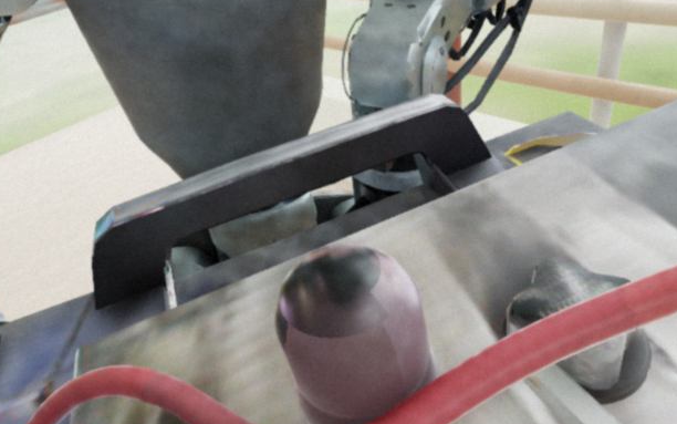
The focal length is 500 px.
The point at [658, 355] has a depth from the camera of 9 cm.
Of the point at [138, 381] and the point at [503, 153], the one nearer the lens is the point at [138, 381].
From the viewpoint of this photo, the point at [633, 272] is 11 cm away.
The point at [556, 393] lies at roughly 8 cm from the camera.
